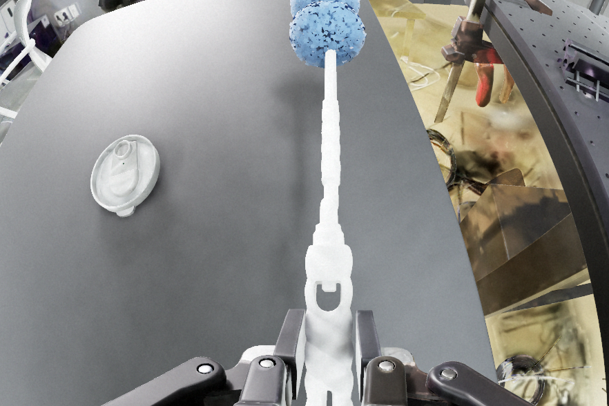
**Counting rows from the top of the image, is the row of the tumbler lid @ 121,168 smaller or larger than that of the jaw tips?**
smaller

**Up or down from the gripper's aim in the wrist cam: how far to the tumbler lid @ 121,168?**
0.066 metres up

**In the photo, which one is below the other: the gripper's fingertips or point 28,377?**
point 28,377

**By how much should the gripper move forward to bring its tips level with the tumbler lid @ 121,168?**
0.159 metres

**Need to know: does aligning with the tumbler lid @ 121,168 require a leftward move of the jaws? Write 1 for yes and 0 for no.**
1

